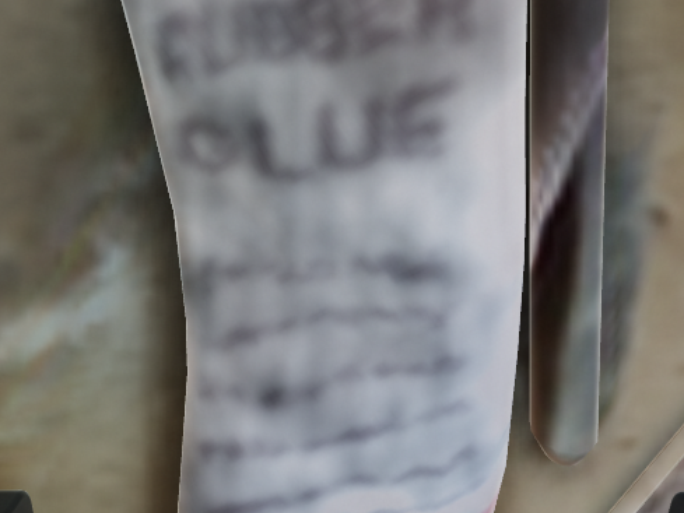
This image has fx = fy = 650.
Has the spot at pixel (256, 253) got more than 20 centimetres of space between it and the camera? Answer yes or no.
no
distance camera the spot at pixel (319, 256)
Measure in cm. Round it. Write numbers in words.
eight centimetres
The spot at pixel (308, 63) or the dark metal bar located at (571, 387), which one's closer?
the spot at pixel (308, 63)
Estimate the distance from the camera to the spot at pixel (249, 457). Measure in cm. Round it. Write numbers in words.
nine centimetres
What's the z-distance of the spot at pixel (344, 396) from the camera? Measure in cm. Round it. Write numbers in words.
nine centimetres
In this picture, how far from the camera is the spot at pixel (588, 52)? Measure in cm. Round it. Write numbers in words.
nine centimetres
